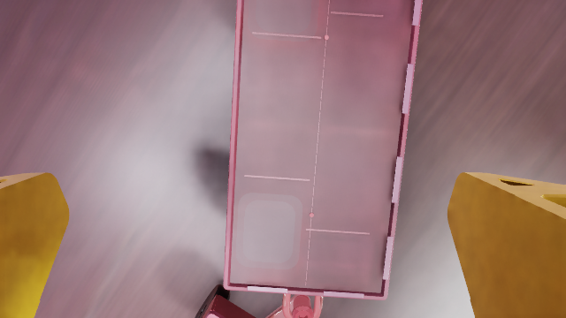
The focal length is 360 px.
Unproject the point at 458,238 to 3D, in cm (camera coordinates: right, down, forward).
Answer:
(4.2, 1.9, 8.5)

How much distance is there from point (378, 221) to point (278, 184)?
0.153 feet

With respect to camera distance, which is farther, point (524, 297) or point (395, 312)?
point (395, 312)

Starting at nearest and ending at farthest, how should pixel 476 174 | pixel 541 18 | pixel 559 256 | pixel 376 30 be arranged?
pixel 559 256, pixel 476 174, pixel 376 30, pixel 541 18

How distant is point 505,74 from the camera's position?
0.188 meters

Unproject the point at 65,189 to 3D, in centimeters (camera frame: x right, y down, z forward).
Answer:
(-12.1, 1.7, 19.8)

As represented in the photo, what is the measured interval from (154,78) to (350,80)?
0.106 metres

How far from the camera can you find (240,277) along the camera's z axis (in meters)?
0.159

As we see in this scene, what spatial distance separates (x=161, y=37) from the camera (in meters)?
0.186

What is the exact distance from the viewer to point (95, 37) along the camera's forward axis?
0.611ft

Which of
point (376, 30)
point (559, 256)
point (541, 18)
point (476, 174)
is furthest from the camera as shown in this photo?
point (541, 18)

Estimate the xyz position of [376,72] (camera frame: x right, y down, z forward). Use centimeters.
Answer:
(3.8, -3.5, 14.6)

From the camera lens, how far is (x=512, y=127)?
7.54 inches

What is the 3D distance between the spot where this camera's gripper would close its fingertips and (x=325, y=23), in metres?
0.086

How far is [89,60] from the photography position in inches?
7.40

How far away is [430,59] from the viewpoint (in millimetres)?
187

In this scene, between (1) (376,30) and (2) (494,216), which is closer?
(2) (494,216)

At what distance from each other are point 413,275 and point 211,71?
16.0 centimetres

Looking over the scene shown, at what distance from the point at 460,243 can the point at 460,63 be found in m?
0.134

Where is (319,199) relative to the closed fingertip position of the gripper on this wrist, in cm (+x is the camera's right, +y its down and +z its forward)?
(2.2, 1.0, 6.6)

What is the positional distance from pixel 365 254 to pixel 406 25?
98 mm

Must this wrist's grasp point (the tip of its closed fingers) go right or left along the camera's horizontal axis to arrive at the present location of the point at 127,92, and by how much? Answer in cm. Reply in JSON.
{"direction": "left", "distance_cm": 7.7}

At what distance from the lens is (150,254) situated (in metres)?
0.203

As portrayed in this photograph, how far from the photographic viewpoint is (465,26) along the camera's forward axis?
0.184 m

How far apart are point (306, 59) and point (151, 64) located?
0.296ft

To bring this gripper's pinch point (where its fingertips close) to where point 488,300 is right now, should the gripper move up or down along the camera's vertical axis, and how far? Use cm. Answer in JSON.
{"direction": "down", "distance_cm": 2.2}
